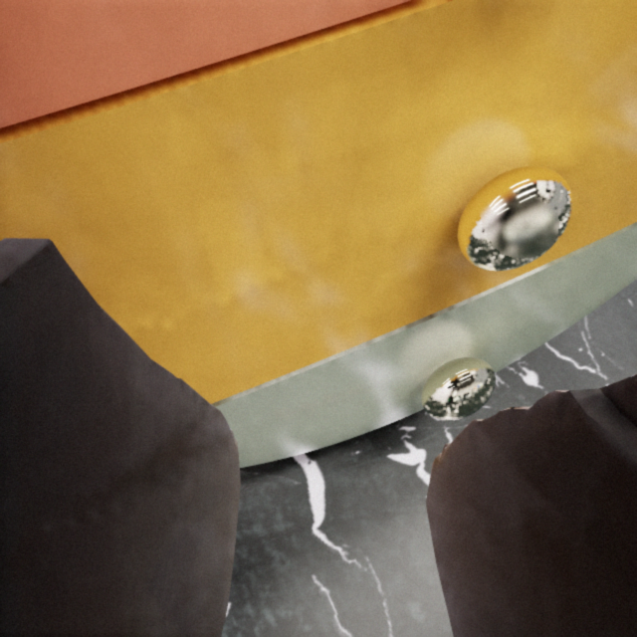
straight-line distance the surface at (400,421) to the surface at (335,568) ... 5.8 centimetres.
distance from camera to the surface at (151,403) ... 4.9 centimetres.
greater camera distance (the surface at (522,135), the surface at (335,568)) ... The surface at (335,568).
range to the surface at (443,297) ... 15.9 centimetres.
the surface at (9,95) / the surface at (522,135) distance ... 8.5 centimetres.
